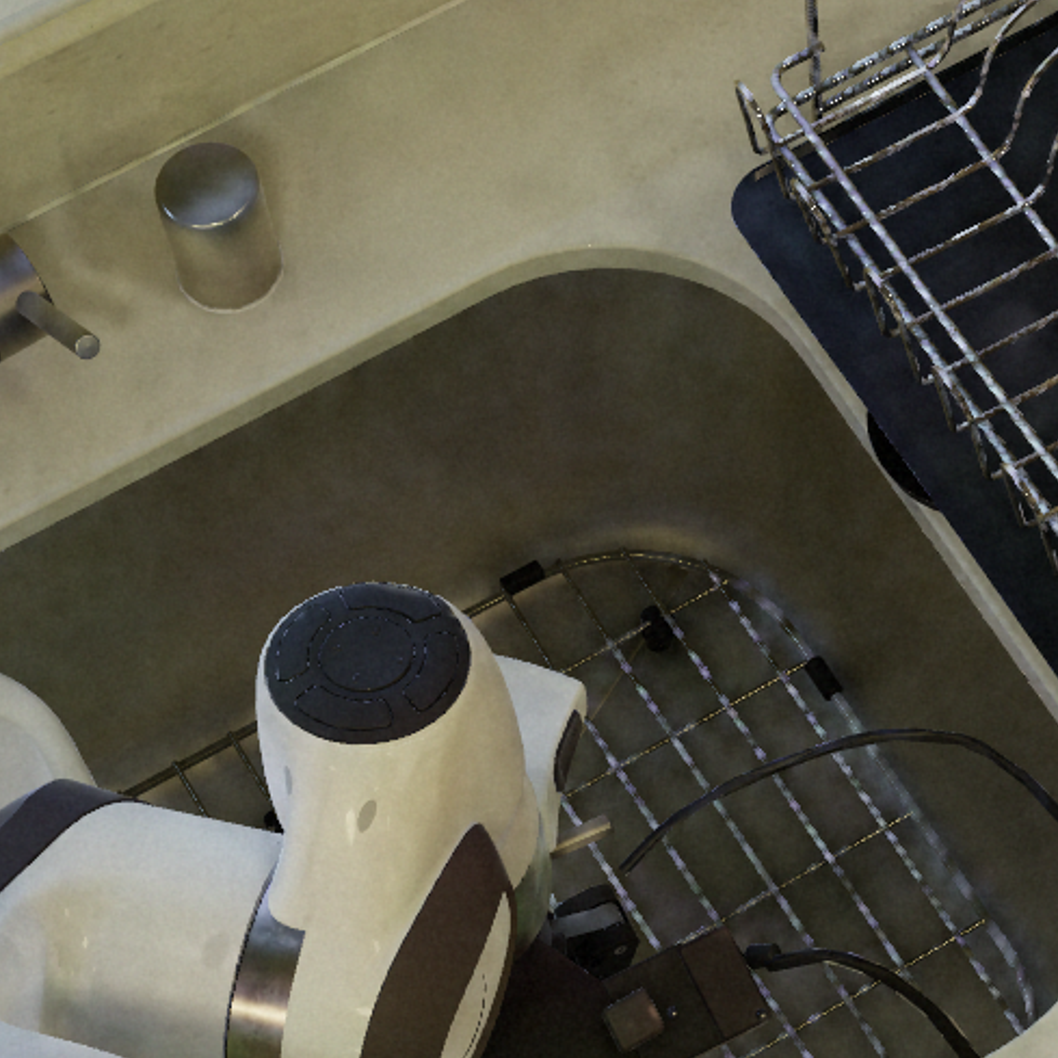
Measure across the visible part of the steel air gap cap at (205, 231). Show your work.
Physical size ≈ 4.2 cm
Endpoints: (168, 243), (267, 212)
Size in pixels = √((267 - 168)² + (243 - 212)²) = 104 px
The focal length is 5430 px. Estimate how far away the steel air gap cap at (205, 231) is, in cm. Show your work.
Depth = focal length × physical size / size in pixels = 5430 × 4.2 / 104 = 219.3 cm
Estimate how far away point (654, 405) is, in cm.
235.4
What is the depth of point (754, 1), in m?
2.305
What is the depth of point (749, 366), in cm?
229.6
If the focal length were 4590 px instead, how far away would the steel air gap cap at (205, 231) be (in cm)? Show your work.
Depth = focal length × physical size / size in pixels = 4590 × 4.2 / 104 = 185.4 cm
